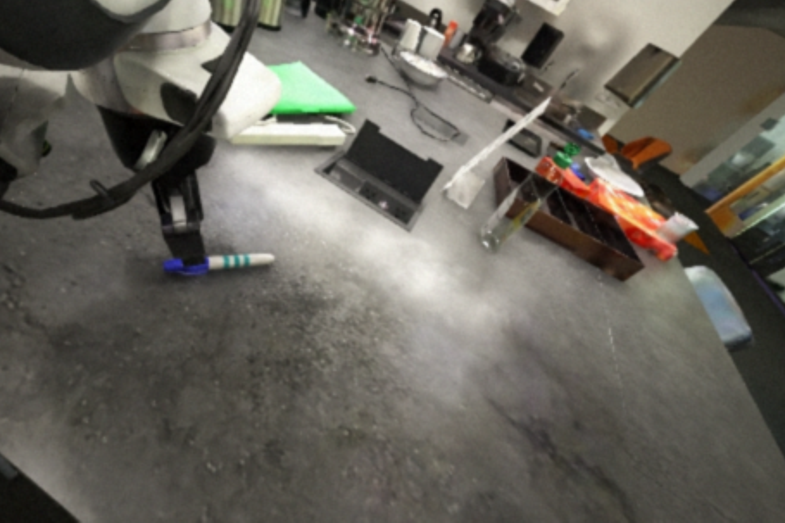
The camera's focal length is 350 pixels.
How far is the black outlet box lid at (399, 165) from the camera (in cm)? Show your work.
True size ≈ 19.7 cm
Edge pixels: (355, 138), (431, 185)
Size in pixels = √((431 - 355)² + (185 - 138)²) = 89 px
Distance = focal length · true size / size in pixels = 350 · 19.7 / 89 = 77.5 cm
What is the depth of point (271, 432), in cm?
34.9
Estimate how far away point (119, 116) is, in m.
0.22
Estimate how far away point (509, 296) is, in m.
0.65
